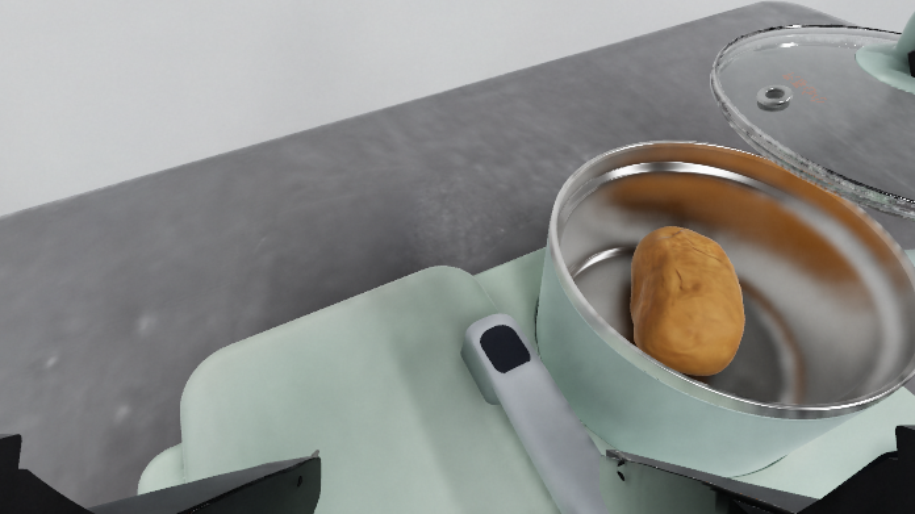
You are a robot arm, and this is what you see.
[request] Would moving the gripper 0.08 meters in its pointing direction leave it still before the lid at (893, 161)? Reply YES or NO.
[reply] NO
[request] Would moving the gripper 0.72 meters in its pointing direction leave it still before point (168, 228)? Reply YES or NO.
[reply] NO
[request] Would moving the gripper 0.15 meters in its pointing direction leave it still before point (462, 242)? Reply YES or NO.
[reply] YES
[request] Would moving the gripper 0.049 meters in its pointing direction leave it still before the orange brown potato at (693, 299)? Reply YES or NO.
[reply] YES
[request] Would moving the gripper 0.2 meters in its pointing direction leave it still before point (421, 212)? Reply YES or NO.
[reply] YES
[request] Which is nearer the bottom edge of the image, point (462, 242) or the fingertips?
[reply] The fingertips are closer to the bottom edge than point (462, 242).
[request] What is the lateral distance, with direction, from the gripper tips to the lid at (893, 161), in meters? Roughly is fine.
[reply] Looks like 0.16 meters right.
